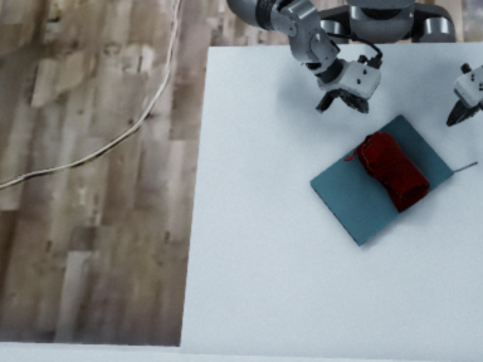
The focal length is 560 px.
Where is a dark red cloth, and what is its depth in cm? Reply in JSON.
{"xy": [391, 174], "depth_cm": 97.9}
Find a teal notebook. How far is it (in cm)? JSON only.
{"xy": [365, 195], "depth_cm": 100.3}
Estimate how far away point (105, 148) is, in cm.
189.3
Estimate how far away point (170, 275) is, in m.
1.76
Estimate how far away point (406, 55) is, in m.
1.10
